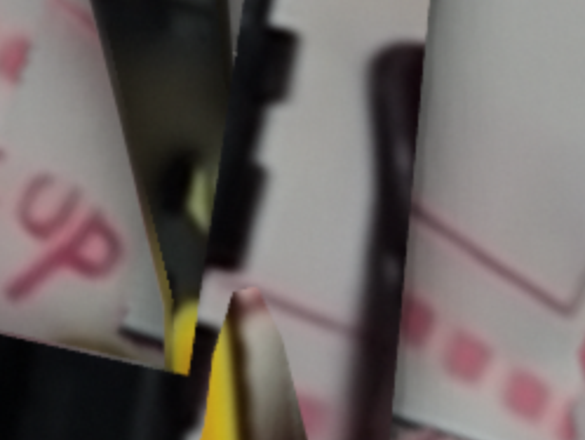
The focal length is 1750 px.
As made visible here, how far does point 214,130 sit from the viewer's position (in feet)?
0.513

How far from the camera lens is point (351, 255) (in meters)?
0.156

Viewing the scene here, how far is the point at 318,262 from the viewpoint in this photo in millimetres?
155

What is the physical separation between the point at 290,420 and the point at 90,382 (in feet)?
0.059

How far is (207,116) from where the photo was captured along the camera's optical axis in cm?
15.6

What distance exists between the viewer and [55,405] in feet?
0.510

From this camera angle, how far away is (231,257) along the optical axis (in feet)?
0.506

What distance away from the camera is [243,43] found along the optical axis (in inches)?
6.09

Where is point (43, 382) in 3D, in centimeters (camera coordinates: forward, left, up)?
(15.5, 2.2, -1.4)

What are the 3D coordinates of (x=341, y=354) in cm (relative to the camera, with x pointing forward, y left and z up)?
(15.6, -0.4, -1.2)

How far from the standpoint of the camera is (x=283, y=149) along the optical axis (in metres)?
0.155

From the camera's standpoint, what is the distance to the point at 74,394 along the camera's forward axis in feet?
0.509

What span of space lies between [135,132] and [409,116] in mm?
25

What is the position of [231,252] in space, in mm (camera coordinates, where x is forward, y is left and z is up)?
(154, 5, -3)
